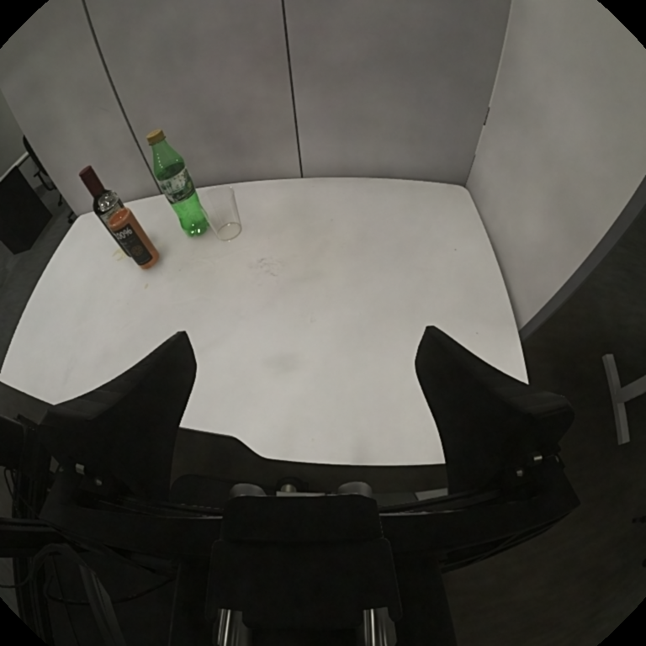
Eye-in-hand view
1. am i right that the spot at pixel [590, 472] is further from camera than the transparent cup located at [223, 206]
Answer in JSON.
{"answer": true}
2. am i right that the spot at pixel [545, 184] is further from camera than the green plastic soda bottle located at [177, 170]
Answer in JSON.
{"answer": false}
3. am i right that the spot at pixel [203, 451] is further from camera than the spot at pixel [239, 374]
Answer in JSON.
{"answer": true}
